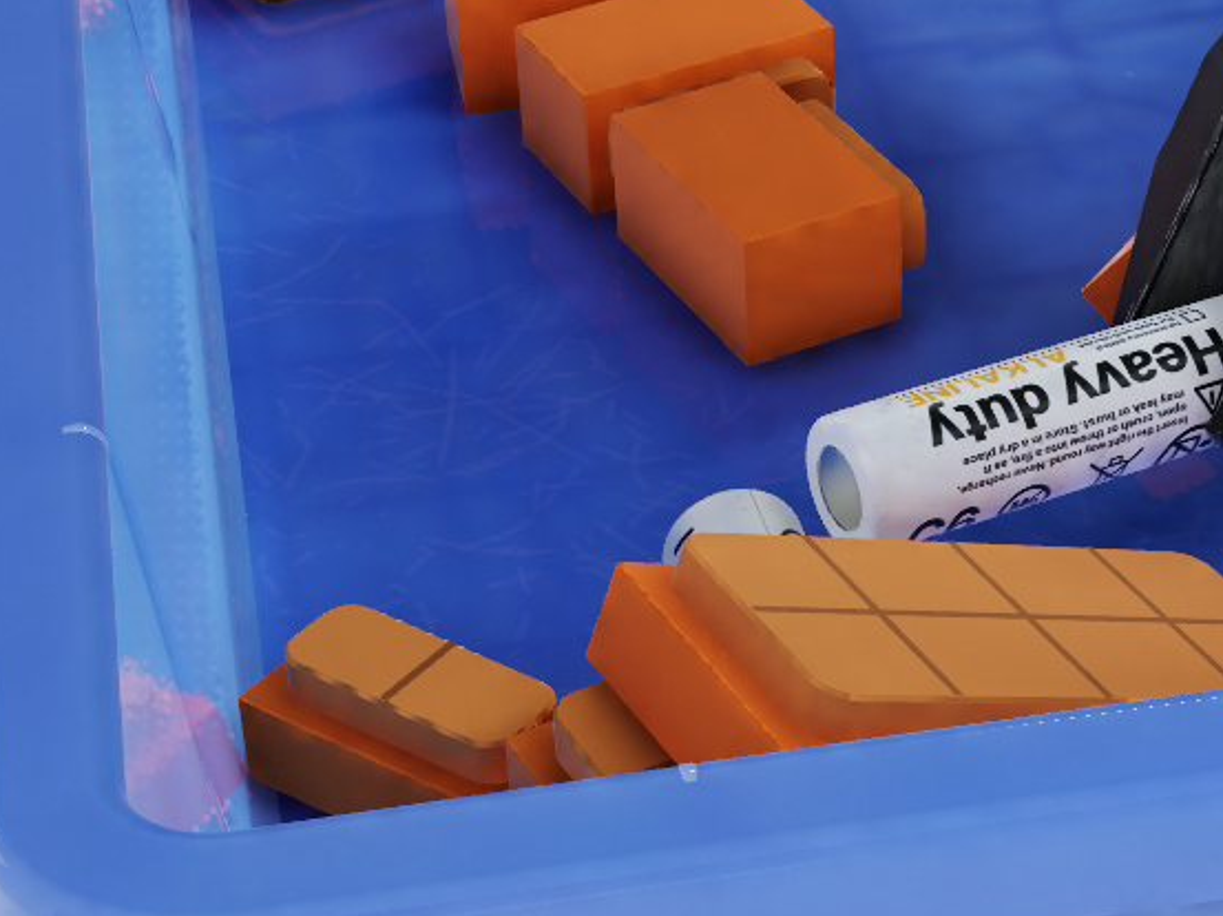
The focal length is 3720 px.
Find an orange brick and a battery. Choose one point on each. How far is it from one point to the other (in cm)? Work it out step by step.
Orange brick: pixel (764, 195), depth ≈ 39.7 cm
Battery: pixel (874, 461), depth ≈ 34.6 cm
Gap in the image plane ≈ 3.3 cm
Depth gap = 39.7 - 34.6 = 5.1 cm
Straight-line distance = sqrt(gap in the image plane^2 + depth gap^2) = sqrt(3.3^2 + 5.1^2) = 6.1 cm
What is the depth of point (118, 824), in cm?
25.0
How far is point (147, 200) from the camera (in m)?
0.374
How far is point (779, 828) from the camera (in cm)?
24.8
